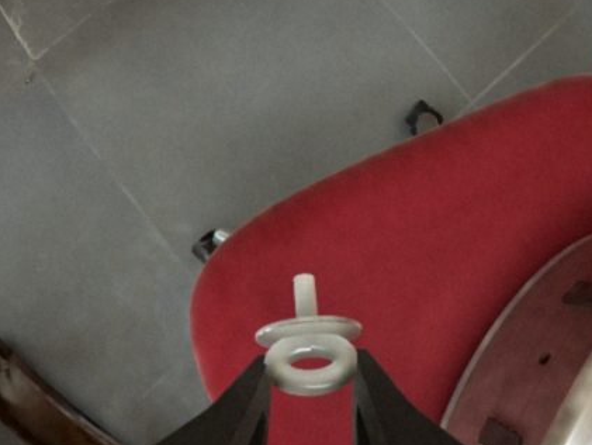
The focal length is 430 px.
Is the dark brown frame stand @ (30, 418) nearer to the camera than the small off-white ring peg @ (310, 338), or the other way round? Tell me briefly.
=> The closer one is the small off-white ring peg.
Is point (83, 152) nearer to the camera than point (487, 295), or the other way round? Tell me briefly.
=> The closer one is point (487, 295).
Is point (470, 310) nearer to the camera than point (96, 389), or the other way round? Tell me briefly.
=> The closer one is point (470, 310).
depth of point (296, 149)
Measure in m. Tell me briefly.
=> It's roughly 0.683 meters from the lens.
